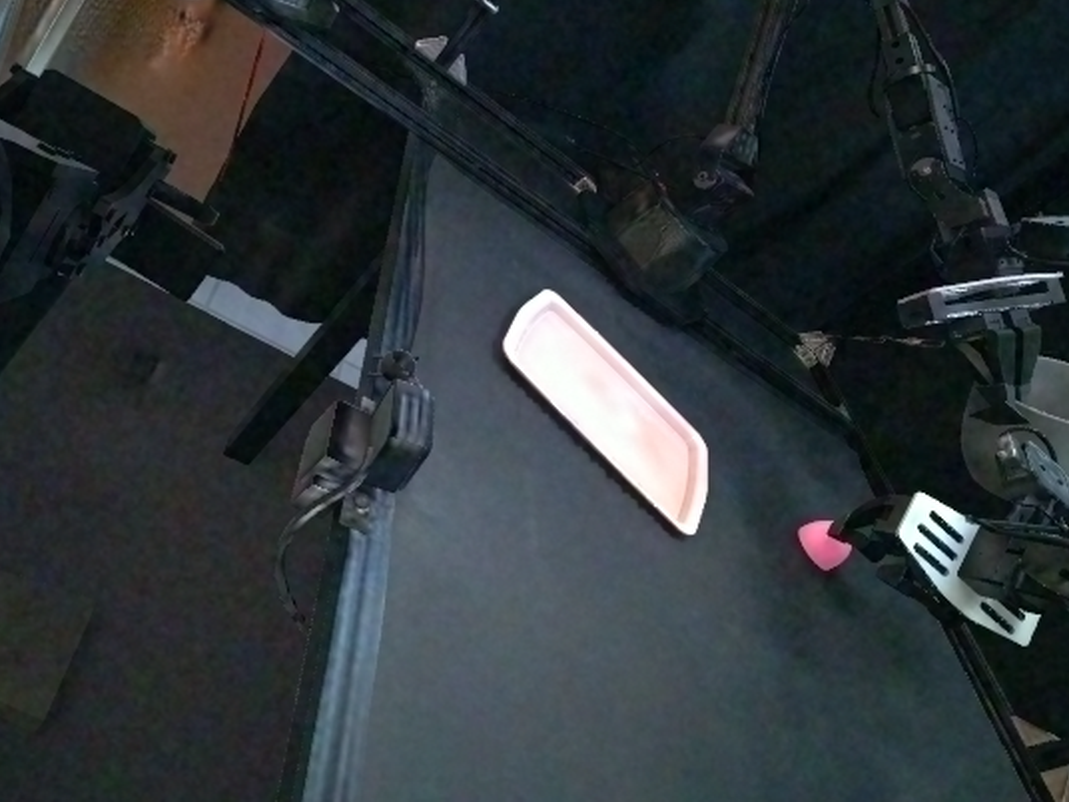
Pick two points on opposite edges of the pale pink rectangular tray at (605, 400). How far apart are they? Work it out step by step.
Real size ≈ 22.6 cm
Edge pixels: (518, 313), (705, 500)
Size in pixels = √((705 − 518)² + (500 − 313)²) = 264 px
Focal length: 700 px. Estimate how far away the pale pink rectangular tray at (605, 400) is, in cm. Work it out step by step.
Distance = focal length × real size / size in pixels = 700 × 22.6 / 264 = 59.9 cm
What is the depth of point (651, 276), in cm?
81.7
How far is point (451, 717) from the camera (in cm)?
33.5
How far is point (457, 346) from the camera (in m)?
0.533
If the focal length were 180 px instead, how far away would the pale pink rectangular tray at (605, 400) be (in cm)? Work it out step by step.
Distance = focal length × real size / size in pixels = 180 × 22.6 / 264 = 15.4 cm
